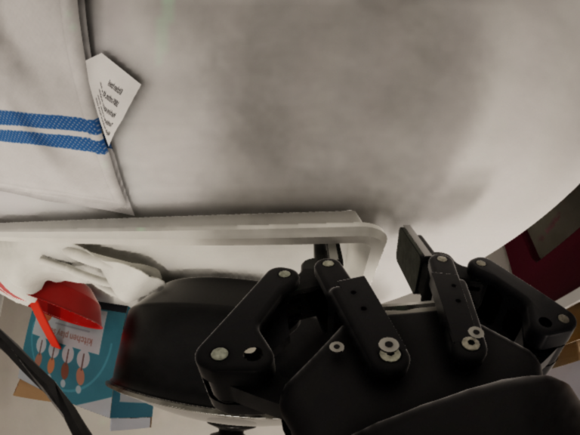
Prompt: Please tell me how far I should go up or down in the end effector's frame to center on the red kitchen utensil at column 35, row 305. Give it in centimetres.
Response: Down: 13.7 cm.

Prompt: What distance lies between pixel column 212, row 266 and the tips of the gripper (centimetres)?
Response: 12.7 cm.

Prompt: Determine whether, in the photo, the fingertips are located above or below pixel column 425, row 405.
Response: Above.

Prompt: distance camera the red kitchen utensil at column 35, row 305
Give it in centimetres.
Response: 28.5 cm.

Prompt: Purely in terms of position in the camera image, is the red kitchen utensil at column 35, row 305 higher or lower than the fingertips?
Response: Lower.

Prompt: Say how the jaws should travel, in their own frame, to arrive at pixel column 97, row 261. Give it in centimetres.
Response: Left: 19.8 cm / down: 3.1 cm / forward: 1.2 cm.

